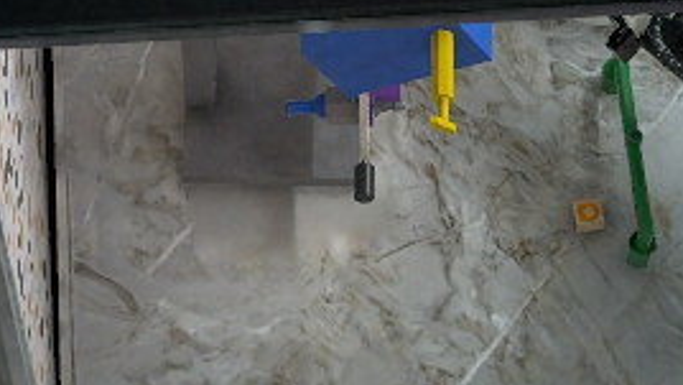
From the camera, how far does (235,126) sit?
7.903 ft

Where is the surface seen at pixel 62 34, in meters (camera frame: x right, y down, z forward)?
(-0.134, -0.076, 1.138)

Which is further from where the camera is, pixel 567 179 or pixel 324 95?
pixel 567 179

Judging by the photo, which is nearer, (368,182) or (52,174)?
(368,182)

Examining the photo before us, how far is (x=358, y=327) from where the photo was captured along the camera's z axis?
2.331 metres

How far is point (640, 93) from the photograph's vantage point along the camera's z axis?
2.464 metres

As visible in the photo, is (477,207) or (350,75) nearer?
(350,75)

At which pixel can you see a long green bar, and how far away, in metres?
[633,256], 2.352 metres

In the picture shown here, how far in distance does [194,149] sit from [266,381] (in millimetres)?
257

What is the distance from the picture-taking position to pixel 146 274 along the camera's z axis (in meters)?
2.351

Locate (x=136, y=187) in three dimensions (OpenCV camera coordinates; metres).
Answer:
(-0.208, -0.005, 2.395)

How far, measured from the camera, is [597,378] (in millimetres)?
2314

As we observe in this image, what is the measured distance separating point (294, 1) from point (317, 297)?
1.237 m

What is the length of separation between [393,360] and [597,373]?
200mm

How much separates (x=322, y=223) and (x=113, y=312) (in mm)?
229

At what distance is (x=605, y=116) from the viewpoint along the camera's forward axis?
2.450 metres

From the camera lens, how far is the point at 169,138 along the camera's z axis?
2422 mm

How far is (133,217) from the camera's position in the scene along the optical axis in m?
2.379
